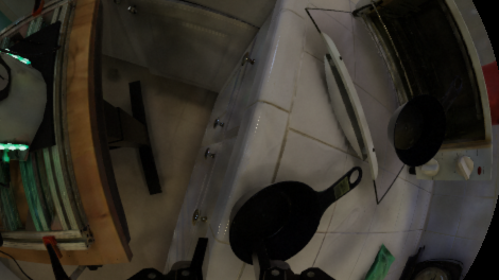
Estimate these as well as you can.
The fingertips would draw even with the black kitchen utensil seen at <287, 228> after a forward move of 5.7 cm.
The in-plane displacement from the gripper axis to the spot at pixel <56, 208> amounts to 27.7 cm to the left and 3.6 cm down.
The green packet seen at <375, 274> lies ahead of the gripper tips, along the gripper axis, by 7.2 cm.
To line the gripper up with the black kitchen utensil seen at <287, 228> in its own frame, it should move 6.2 cm to the right and 2.0 cm down.
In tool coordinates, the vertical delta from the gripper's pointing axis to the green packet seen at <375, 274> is 17.6 cm down.
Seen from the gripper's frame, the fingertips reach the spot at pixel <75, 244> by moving 25.0 cm to the left, 9.6 cm down and 6.6 cm forward.
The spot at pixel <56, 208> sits 28.7 cm from the gripper's fingertips.
